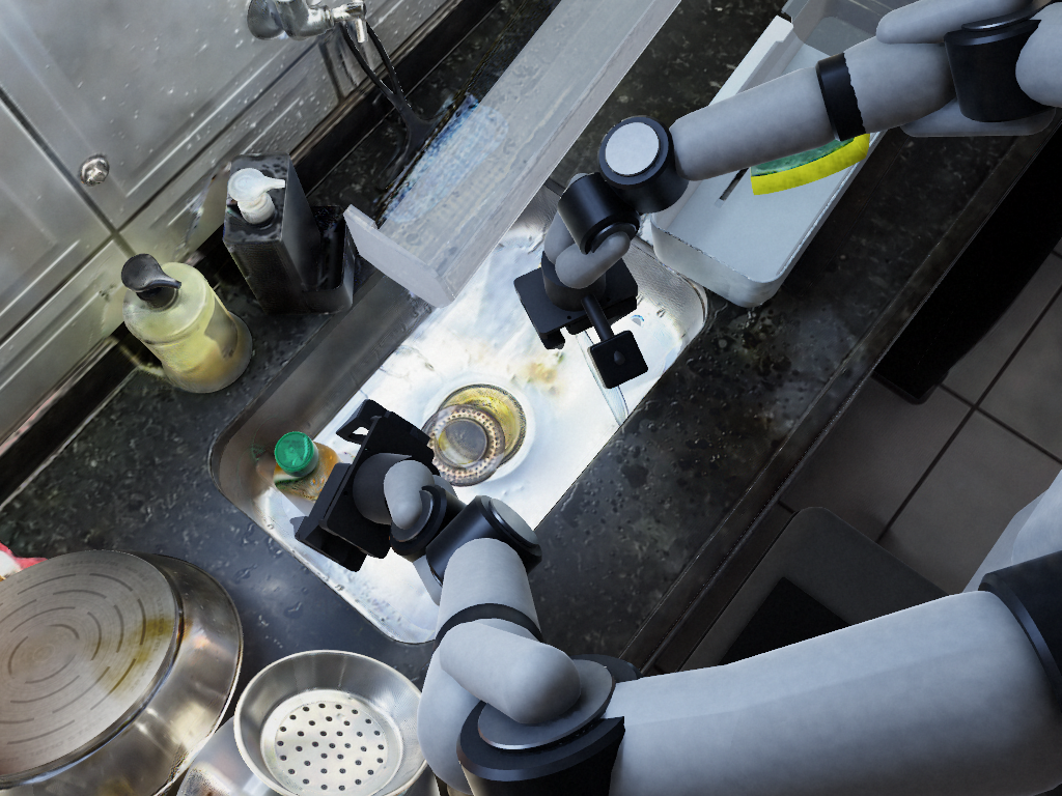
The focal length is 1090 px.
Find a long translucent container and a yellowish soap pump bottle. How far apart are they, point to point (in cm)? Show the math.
Long translucent container: at (514, 126), depth ≈ 109.7 cm
Yellowish soap pump bottle: at (210, 353), depth ≈ 97.0 cm
Offset in the image plane ≈ 35.8 cm
Depth offset = 109.7 - 97.0 = 12.7 cm
Straight-line distance = √(offset in the image plane² + depth offset²) = √(35.8² + 12.7²) = 38.0 cm
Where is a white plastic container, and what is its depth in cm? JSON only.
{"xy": [745, 294], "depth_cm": 98.4}
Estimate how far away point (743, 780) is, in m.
0.418
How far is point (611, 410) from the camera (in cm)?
112.2
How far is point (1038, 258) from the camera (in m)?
1.408
